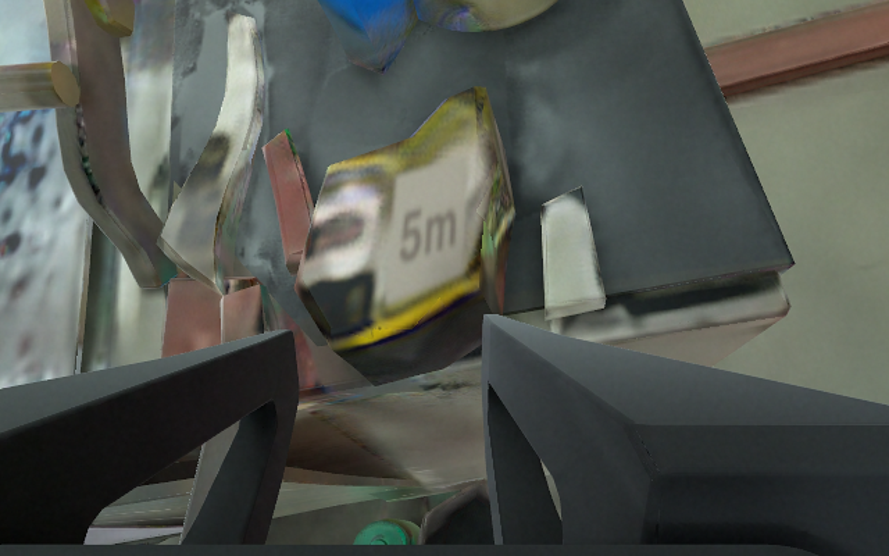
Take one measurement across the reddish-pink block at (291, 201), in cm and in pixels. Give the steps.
Actual size ≈ 1.3 cm
Edges: (276, 205), (311, 198)
Size in pixels = √((311 - 276)² + (205 - 198)²) = 36 px
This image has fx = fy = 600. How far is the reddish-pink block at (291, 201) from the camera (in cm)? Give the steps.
Depth = focal length × actual size / size in pixels = 600 × 1.3 / 36 = 21.7 cm
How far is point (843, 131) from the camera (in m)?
1.117
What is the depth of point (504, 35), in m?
0.258
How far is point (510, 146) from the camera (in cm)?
23.7
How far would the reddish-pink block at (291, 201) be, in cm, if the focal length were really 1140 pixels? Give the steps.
Depth = focal length × actual size / size in pixels = 1140 × 1.3 / 36 = 41.2 cm
